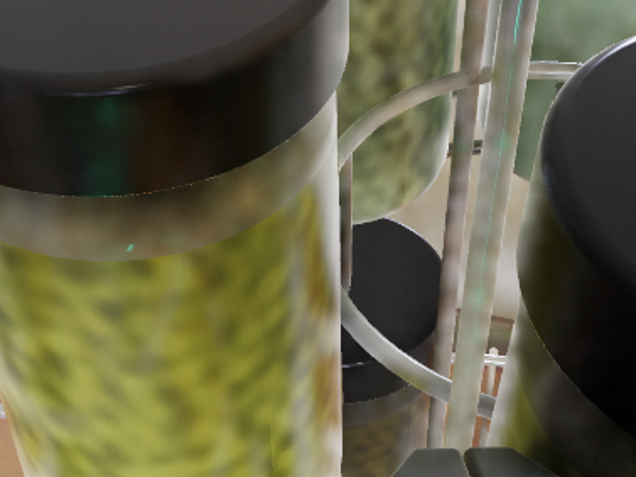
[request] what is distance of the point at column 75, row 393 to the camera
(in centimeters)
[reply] 13.6 centimeters.
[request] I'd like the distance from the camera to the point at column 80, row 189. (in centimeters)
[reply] 11.3 centimeters.
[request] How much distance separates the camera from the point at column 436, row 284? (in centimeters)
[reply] 26.5 centimeters.
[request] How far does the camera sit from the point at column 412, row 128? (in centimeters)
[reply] 21.3 centimeters.
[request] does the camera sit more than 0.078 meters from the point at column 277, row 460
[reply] Yes.
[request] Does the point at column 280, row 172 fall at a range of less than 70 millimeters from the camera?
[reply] No.
